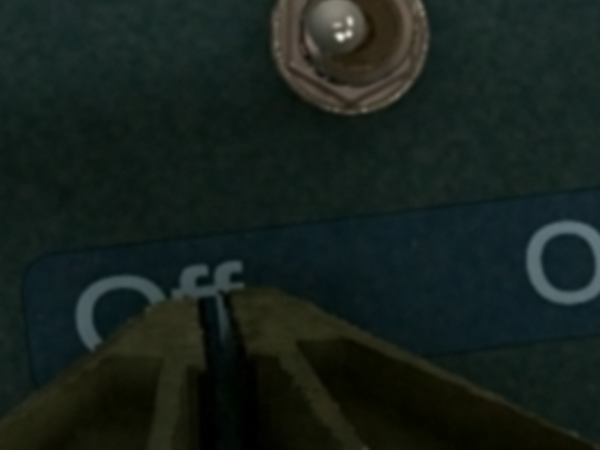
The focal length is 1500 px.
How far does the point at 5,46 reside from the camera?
0.513 feet

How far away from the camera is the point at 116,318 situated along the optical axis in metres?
0.158

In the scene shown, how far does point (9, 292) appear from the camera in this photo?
0.157 metres

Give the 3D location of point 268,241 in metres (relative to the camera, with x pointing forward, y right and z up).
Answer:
(0.159, -0.003, -0.002)

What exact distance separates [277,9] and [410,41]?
1.5cm

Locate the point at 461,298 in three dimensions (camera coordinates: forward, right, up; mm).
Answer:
(161, 17, -8)

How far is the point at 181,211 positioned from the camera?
15.8 centimetres

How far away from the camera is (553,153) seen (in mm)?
162

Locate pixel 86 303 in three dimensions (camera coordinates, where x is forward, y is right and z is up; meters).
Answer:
(0.157, -0.022, -0.008)

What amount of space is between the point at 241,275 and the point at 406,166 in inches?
0.83

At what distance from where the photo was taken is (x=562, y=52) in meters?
0.162

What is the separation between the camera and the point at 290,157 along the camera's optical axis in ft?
0.523

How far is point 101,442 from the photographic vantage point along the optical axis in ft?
0.390

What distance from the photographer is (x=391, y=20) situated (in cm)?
15.3
